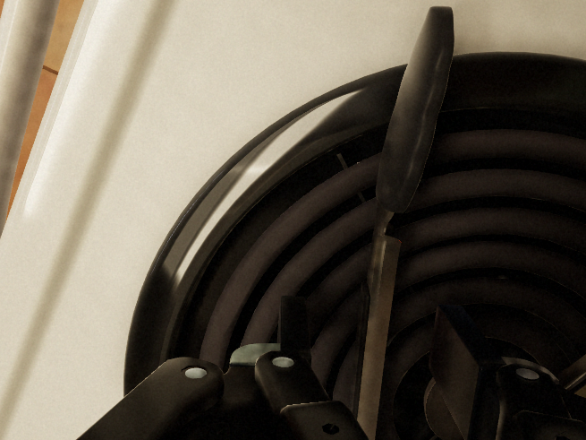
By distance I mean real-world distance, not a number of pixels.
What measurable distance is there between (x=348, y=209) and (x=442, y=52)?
2.82 inches

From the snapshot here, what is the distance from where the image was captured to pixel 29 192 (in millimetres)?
177

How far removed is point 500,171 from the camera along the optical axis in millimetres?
176

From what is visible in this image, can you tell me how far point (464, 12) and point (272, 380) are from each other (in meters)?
0.123

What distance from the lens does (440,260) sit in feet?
0.597

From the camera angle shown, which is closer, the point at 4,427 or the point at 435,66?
the point at 435,66

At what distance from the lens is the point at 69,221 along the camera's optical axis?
7.10 inches

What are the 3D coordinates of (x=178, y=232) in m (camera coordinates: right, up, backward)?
(-0.037, -0.004, -0.183)

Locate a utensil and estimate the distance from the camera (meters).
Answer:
(406, 137), 0.142 meters

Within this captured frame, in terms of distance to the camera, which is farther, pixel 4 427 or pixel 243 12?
pixel 4 427

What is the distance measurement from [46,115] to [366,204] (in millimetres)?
103

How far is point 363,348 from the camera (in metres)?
0.170

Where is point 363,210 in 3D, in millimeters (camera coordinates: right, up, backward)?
(22, 3, -178)

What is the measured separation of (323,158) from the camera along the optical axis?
0.621ft

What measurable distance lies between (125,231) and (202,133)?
0.042 m

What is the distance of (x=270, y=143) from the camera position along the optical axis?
176 mm

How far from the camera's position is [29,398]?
20.3 centimetres

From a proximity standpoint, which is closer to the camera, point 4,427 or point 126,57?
point 126,57
